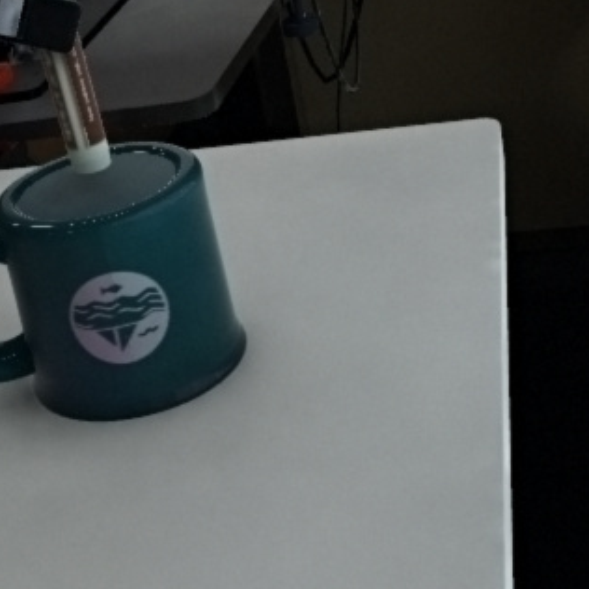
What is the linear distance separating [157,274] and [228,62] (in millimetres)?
416

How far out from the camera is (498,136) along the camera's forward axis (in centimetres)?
80.9

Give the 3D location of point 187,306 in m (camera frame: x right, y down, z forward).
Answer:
(-0.046, 0.005, 0.592)

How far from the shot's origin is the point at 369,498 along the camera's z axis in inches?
20.32

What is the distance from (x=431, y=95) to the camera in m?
2.398

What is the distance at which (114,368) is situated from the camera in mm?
590

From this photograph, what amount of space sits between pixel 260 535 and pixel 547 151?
198.7 centimetres

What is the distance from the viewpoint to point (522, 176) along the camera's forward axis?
2442 millimetres

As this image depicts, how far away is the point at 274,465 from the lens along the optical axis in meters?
0.547

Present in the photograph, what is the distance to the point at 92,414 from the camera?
1.969 feet

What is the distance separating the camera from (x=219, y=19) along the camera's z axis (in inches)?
42.21

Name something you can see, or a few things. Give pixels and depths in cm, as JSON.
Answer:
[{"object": "dark teal mug", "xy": [174, 330], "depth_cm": 59.1}, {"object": "marker", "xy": [71, 79], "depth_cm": 57.4}]

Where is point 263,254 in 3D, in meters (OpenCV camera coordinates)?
(-0.016, -0.021, 0.724)
